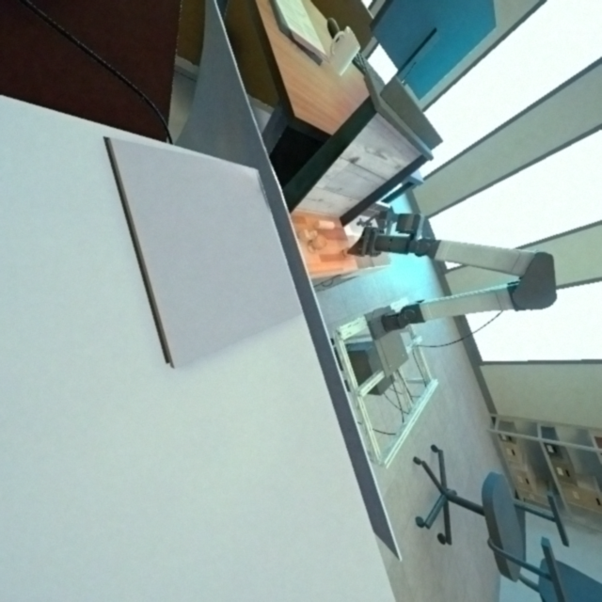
How broad is the thin grey slab in centimetres? Answer in JSON. Answer: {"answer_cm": 21.9}
